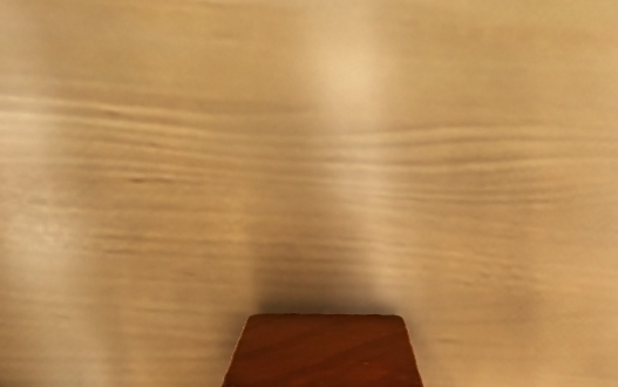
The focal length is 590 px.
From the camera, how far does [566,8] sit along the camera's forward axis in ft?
0.555

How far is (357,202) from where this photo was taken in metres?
0.181

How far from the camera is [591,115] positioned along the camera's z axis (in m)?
0.174

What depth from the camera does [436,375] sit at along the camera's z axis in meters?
0.189

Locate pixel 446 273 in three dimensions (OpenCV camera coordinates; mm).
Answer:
(44, 26, 183)

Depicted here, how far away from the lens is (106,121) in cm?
18.0

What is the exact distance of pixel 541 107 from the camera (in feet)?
0.570

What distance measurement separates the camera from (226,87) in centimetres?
17.6

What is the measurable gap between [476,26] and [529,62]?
0.061 feet

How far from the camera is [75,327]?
0.191 m

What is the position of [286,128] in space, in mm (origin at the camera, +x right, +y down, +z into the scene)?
(-6, -19, 178)

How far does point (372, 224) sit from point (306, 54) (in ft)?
0.178

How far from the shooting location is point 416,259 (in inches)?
7.21

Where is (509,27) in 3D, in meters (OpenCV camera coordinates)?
(0.057, -0.047, 0.170)
